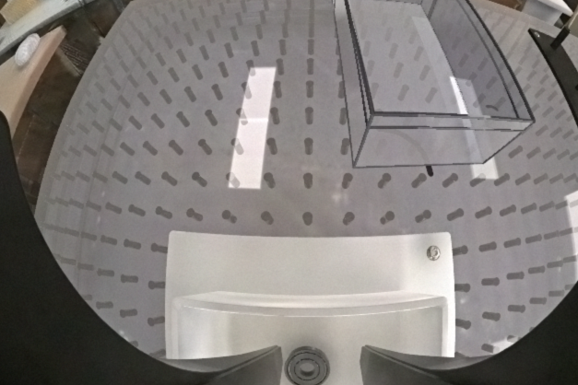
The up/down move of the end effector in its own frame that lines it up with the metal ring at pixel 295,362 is 2.7 cm down.
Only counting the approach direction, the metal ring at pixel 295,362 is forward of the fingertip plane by 1.7 cm.
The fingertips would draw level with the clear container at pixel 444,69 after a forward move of 13.7 cm.
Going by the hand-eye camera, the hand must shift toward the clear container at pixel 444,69 up.
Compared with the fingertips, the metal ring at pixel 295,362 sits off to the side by 1.3 cm left.
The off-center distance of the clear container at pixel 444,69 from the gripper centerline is 10.8 cm right.
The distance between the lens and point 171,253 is 13.9 cm.
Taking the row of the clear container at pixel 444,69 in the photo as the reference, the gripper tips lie below it.
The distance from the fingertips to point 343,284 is 4.9 cm.
